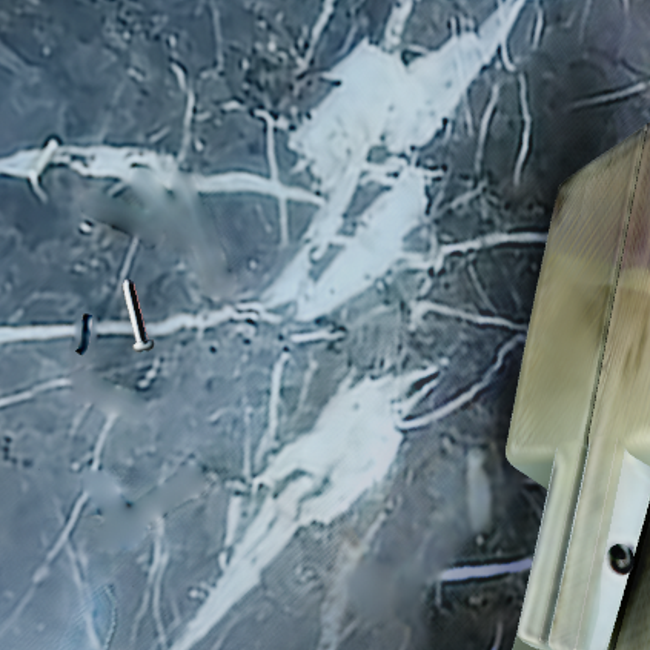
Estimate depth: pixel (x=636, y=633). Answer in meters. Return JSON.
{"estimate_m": 0.121}
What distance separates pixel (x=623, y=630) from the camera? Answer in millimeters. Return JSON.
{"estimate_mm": 123}
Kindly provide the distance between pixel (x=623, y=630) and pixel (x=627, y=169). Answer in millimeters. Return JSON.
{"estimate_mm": 97}
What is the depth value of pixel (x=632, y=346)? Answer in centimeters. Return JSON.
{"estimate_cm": 13.5}
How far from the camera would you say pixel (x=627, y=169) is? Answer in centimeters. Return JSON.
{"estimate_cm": 16.0}
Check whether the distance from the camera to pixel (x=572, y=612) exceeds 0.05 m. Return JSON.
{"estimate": true}
